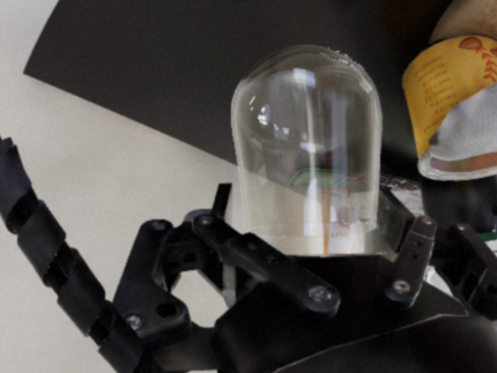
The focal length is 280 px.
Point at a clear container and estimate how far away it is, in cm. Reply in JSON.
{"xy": [311, 149], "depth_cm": 11.9}
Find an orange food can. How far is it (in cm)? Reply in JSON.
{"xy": [457, 97], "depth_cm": 11.5}
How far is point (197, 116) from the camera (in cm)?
24.3
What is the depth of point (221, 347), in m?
0.06
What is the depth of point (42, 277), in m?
0.05
